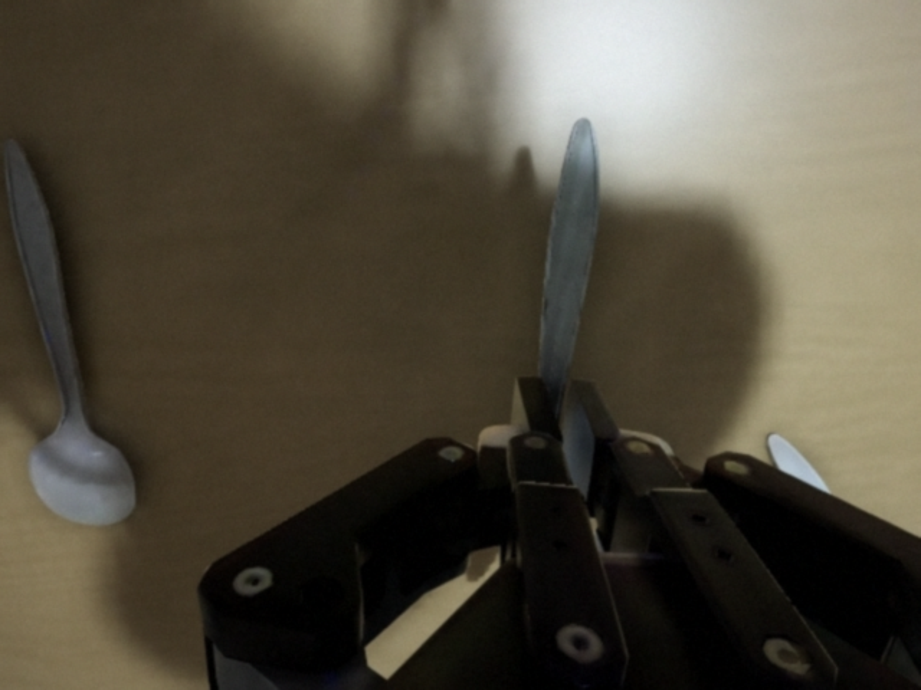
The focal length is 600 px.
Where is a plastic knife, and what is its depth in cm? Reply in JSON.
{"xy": [574, 181], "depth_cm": 15.2}
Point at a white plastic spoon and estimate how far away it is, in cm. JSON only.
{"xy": [102, 473], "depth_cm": 21.4}
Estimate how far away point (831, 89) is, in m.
0.185
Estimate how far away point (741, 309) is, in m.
0.207
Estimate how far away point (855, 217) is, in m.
0.197
